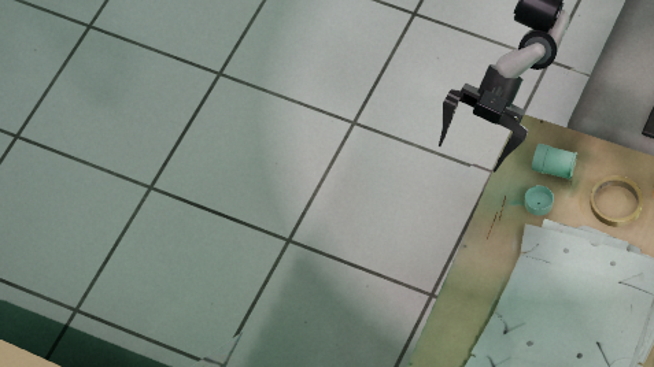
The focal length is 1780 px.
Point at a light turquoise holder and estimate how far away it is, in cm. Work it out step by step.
Position in the image: (543, 155)
Opposite edges: (533, 156), (574, 166)
Apparent span = √((574 - 533)² + (166 - 156)²) = 42 px
True span ≈ 7.1 cm
Distance = focal length × true span / apparent span = 1780 × 7.1 / 42 = 300.9 cm
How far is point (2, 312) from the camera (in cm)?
324.0
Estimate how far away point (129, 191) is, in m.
3.366
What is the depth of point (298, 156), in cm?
340.4
